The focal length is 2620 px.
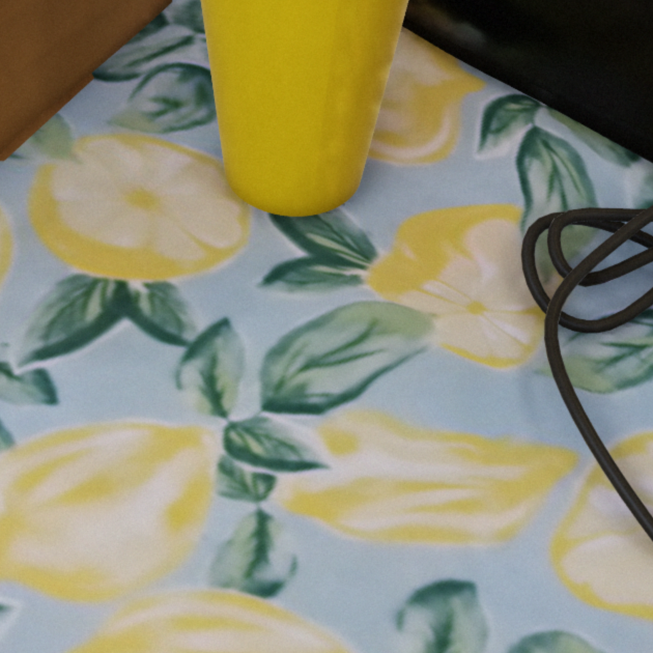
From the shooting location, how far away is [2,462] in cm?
81.4

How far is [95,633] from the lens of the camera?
2.519ft

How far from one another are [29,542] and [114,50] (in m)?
0.237

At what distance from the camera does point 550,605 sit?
0.785 meters

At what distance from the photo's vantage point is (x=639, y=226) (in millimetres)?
865

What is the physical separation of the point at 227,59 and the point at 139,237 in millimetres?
74

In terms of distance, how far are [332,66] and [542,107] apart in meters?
0.127

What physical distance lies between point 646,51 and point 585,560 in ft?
0.781

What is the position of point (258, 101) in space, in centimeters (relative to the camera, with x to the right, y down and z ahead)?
(-2.2, -7.4, 86.1)

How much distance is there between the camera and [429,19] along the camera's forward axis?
0.967m

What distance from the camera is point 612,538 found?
806 mm

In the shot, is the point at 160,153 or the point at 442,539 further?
the point at 160,153

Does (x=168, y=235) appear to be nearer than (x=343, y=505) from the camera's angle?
No

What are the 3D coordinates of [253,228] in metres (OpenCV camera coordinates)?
(-0.025, -0.034, 0.898)

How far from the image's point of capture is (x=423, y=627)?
2.548 feet

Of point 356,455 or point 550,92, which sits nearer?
point 356,455

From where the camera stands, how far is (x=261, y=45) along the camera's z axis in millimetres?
840
